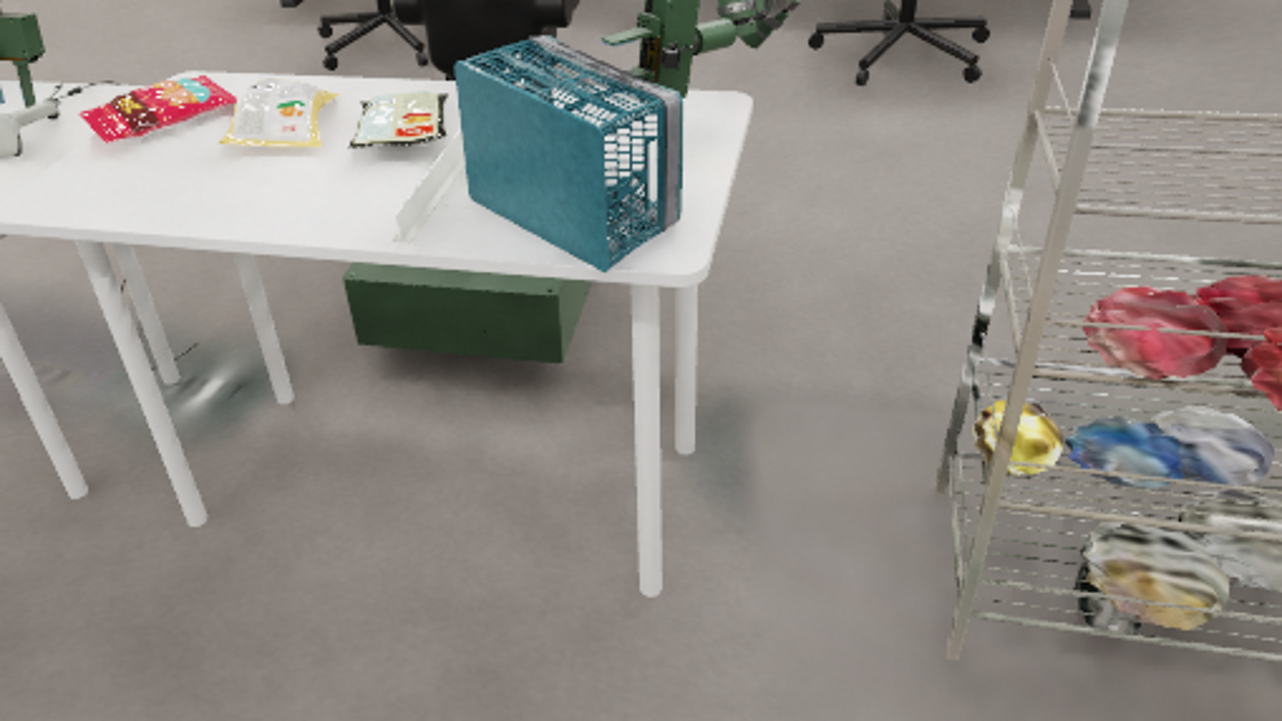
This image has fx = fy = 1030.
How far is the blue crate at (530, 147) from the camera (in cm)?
146.1
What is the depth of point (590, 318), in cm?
259.7
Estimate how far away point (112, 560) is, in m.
2.061
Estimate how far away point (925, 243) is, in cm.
275.8
